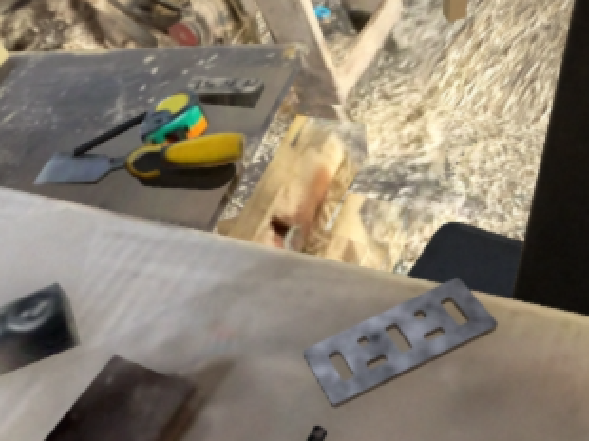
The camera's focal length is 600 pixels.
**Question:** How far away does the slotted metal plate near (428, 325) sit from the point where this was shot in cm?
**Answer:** About 22.3 cm

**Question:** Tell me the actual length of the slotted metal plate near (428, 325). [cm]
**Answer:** About 6.8 cm

